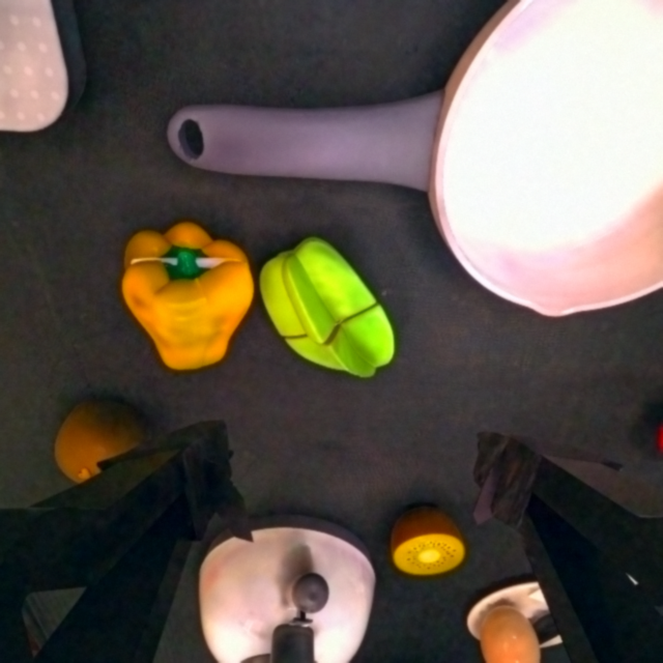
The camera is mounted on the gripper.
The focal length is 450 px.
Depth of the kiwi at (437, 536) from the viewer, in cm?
about 27.2 cm
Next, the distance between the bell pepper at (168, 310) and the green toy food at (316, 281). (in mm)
about 57 mm
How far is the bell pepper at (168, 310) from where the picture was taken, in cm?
about 16.2 cm
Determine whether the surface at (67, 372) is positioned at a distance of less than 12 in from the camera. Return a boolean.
true
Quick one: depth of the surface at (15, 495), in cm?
about 29.5 cm
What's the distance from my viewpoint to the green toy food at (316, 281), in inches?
about 7.1 in
